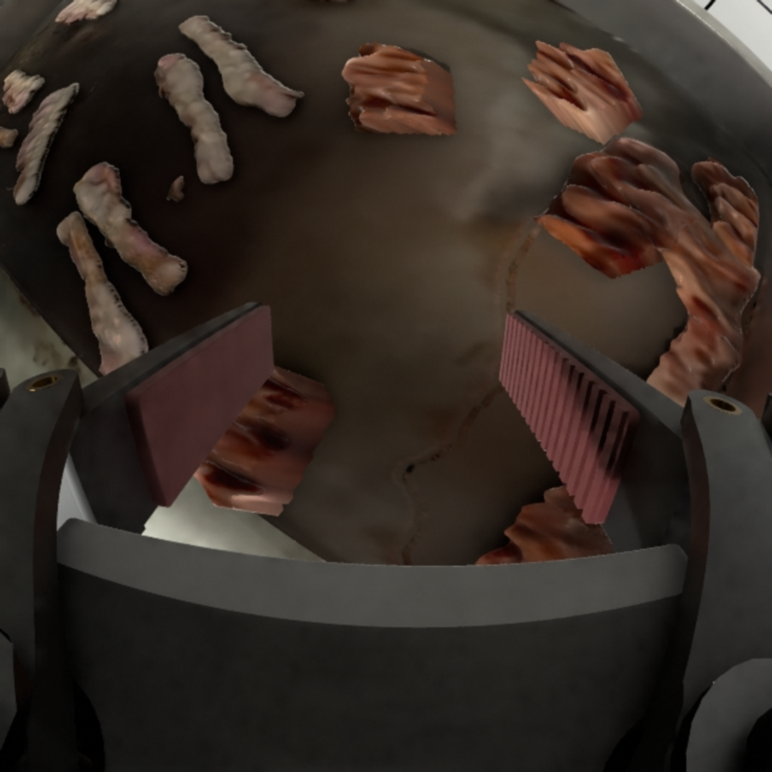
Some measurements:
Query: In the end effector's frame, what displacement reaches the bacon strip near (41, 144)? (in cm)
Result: 31.5 to the left, 15.4 up, 15.2 forward
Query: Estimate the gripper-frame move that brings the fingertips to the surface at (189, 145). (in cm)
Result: 14.2 to the left, 10.7 up, 14.4 forward
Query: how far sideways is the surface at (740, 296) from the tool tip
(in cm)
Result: 25.9 to the right
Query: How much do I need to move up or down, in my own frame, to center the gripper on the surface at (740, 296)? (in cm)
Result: 1.6 up
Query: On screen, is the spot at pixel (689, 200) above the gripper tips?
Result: yes
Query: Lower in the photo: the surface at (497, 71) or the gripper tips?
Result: the gripper tips
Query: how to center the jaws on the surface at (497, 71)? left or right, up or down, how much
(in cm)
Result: 7.7 to the right, 16.3 up
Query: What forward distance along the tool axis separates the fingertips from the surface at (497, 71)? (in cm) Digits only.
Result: 17.0
